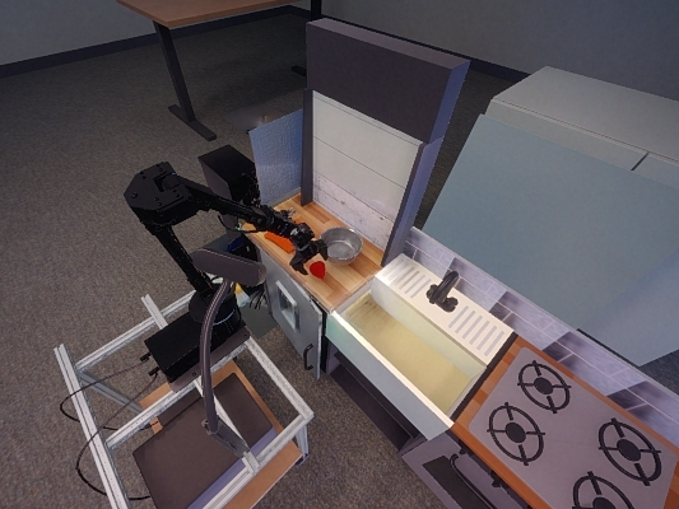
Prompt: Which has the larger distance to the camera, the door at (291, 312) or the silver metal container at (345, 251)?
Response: The more distant is the door.

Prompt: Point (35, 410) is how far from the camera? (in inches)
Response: About 38.5 inches from the camera.

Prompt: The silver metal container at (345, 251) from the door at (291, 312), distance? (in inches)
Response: 12.6 inches or so.

